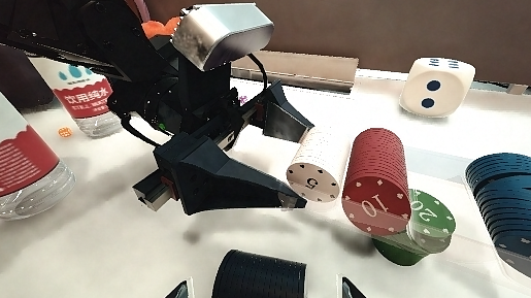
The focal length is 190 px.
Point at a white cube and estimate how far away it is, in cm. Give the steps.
Location: (439, 84)
Opposite edges: (427, 116), (446, 58)
Span in the image = √((446 − 427)² + (116 − 58)²) = 61 px
Actual span ≈ 10.6 cm
Depth = focal length × actual span / span in the image = 190 × 10.6 / 61 = 33.0 cm
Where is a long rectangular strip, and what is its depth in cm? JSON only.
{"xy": [341, 72], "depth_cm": 47.8}
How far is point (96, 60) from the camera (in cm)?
14.2
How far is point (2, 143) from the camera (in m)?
0.163
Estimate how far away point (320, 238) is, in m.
0.173
